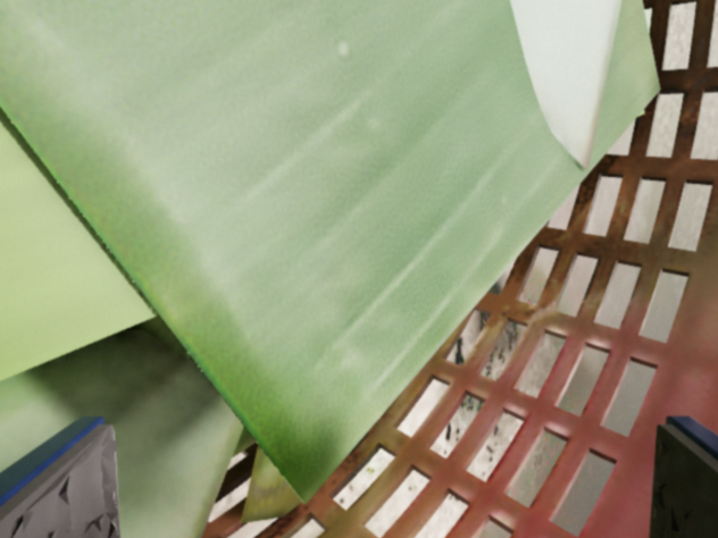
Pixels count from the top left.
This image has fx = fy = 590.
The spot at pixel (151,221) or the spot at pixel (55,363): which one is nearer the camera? spot at pixel (151,221)
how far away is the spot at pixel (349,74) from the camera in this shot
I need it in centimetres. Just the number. 11.6
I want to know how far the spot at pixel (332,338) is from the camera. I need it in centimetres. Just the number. 12.0
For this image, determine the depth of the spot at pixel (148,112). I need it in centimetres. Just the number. 9.2
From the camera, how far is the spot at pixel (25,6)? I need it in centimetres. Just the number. 8.0
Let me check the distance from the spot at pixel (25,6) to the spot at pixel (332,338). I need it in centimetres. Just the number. 7.4
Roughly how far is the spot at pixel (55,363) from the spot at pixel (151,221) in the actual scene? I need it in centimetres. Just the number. 5.5
